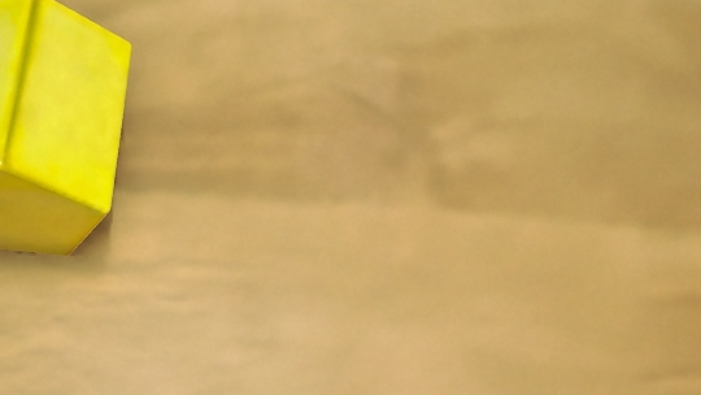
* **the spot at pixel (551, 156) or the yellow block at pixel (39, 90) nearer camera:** the yellow block at pixel (39, 90)
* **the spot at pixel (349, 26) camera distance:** 27 centimetres
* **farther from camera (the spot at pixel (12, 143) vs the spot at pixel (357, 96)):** the spot at pixel (357, 96)
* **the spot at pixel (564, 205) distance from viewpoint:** 26 centimetres
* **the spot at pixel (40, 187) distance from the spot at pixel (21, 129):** 1 centimetre
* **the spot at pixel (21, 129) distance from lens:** 20 centimetres
